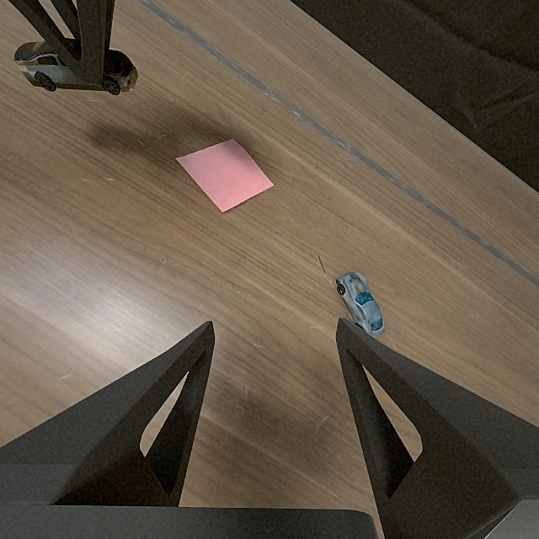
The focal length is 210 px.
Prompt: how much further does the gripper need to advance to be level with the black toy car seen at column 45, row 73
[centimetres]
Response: 11.2

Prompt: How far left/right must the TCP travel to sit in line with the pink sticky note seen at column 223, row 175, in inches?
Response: left: 2.1

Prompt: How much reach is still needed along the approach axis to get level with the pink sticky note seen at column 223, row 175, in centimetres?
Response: 16.6

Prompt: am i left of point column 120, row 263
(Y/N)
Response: N.

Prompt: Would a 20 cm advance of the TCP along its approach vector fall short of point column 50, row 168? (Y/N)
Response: N.

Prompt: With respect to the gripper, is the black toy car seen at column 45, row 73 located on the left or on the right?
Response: left

